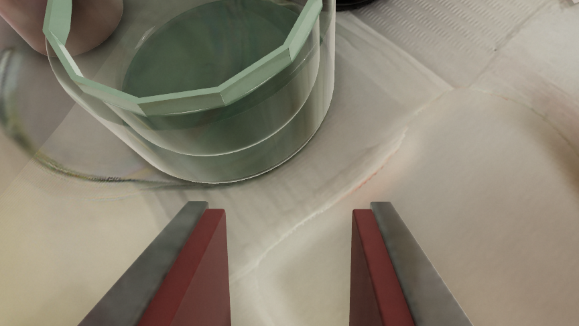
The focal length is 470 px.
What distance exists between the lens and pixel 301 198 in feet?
0.429

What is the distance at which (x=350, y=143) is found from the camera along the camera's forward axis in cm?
13.6

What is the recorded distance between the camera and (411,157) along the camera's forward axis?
13.1 cm

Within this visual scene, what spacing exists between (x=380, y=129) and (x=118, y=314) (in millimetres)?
103

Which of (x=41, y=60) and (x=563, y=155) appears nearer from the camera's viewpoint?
(x=563, y=155)

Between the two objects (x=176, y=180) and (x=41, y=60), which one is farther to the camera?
(x=41, y=60)

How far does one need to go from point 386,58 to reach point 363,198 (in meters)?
0.048

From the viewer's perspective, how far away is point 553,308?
4.34 inches

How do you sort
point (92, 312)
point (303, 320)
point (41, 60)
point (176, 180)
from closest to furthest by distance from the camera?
point (92, 312) < point (303, 320) < point (176, 180) < point (41, 60)

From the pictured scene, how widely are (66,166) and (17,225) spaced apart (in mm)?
21

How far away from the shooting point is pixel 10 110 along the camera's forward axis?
6.20 inches

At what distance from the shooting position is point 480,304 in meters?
0.113

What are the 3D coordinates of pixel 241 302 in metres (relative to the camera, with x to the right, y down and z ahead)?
(-0.012, 0.036, 0.121)

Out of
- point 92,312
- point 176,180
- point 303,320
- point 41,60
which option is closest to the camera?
point 92,312

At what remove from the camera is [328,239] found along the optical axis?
125mm

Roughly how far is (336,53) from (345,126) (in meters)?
0.027

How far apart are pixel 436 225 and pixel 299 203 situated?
0.037 meters

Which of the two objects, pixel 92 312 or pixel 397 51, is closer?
pixel 92 312

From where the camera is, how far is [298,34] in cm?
10.1

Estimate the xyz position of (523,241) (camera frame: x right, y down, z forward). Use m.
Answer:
(0.060, 0.020, 0.118)

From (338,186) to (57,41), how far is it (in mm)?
78

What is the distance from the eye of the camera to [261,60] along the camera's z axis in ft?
0.320

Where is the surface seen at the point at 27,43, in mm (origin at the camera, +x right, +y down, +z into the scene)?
(-93, -42, 169)
